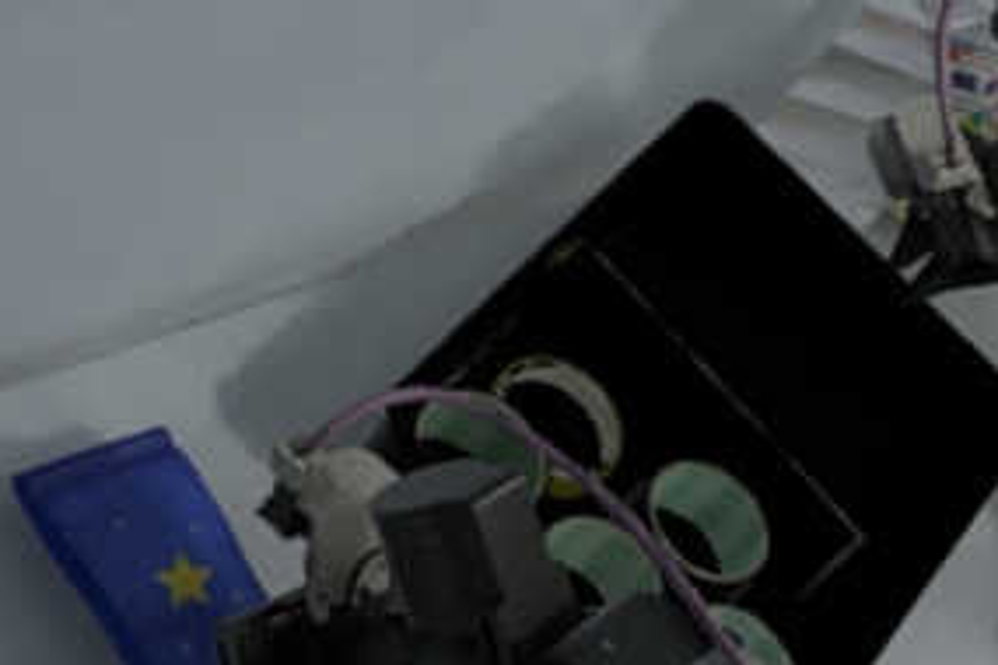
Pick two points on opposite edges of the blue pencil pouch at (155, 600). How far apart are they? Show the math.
Actual span ≈ 8.5 cm
Endpoints: (105, 634), (239, 546)
Apparent span = √((239 − 105)² + (634 − 546)²) = 160 px
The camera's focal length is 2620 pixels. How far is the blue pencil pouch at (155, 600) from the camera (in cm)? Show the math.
Depth = focal length × actual span / apparent span = 2620 × 8.5 / 160 = 139.2 cm
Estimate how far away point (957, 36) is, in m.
1.802
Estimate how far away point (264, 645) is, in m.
1.238
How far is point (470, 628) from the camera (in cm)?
117.5
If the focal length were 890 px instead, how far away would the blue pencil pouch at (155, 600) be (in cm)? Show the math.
Depth = focal length × actual span / apparent span = 890 × 8.5 / 160 = 47.3 cm
